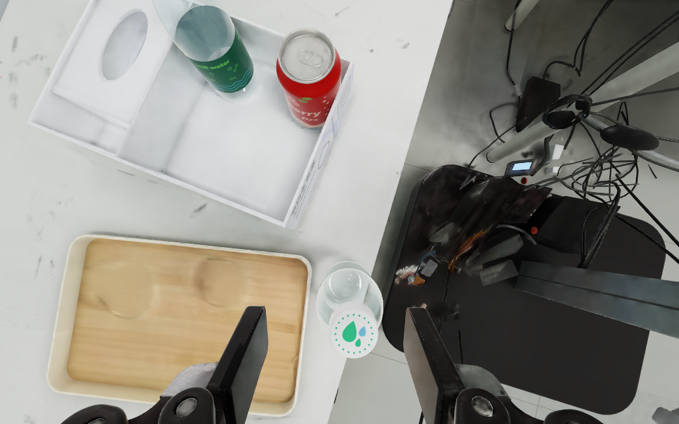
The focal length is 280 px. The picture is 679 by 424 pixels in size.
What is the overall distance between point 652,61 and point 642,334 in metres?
0.69

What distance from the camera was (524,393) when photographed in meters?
0.86

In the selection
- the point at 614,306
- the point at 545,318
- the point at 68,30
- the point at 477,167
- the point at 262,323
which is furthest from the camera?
the point at 477,167

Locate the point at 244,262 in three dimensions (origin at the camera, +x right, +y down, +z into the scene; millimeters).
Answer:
(-122, 65, 363)

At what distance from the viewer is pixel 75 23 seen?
396 millimetres

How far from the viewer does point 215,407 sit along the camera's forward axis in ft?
0.24

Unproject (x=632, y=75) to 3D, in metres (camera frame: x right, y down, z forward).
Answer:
(0.495, -0.231, 0.479)

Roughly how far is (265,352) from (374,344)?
8.8cm

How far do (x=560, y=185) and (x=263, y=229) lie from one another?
0.98m

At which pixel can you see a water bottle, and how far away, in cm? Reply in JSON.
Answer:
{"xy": [190, 32], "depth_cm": 25.2}

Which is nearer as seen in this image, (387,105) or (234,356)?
(234,356)

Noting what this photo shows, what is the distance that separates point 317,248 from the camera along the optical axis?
0.37m

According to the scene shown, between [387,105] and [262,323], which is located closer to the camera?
[262,323]

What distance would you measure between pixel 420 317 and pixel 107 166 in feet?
1.48

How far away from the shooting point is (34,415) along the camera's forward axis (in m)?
0.35

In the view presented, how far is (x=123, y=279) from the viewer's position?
0.36 metres

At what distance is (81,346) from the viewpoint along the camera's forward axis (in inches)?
13.98

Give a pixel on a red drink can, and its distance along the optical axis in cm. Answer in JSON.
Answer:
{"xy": [312, 84], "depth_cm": 26.9}

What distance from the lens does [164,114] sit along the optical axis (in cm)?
33.8
